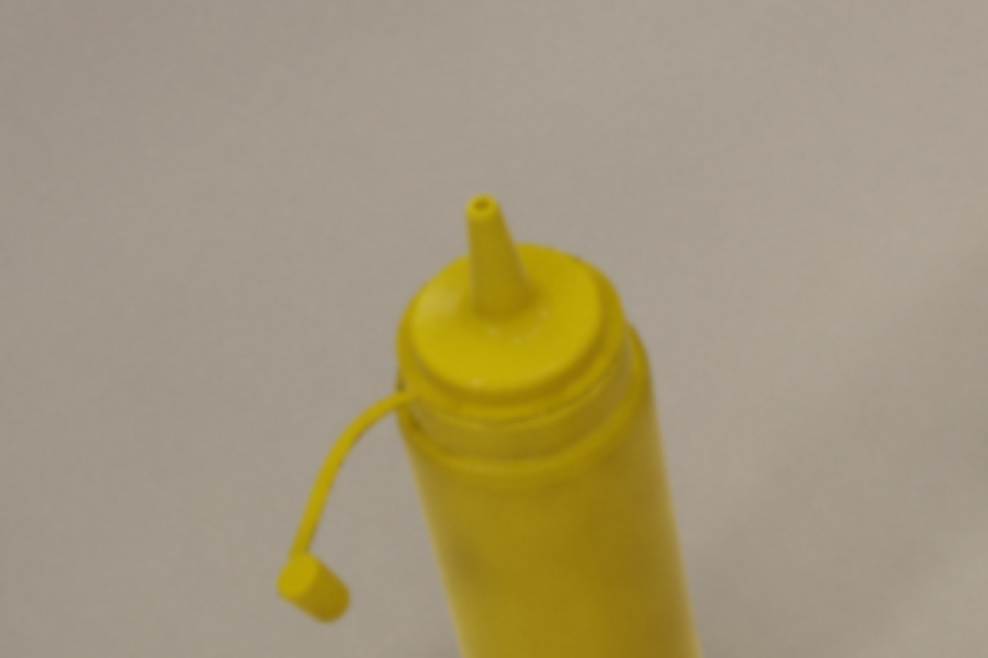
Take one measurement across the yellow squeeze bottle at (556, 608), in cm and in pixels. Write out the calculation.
True size: about 4.6 cm
Edge pixels: (457, 636), (684, 574)
Size in pixels = sqrt((684 - 457)^2 + (636 - 574)^2) = 235 px
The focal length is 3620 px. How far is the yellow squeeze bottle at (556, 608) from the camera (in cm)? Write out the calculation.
Depth = focal length * true size / size in pixels = 3620 * 4.6 / 235 = 70.9 cm
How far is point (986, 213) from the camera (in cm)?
87.6
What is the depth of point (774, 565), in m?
0.807
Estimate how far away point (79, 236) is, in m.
0.884
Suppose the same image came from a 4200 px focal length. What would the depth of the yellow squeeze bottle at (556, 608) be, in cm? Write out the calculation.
Depth = focal length * true size / size in pixels = 4200 * 4.6 / 235 = 82.2 cm
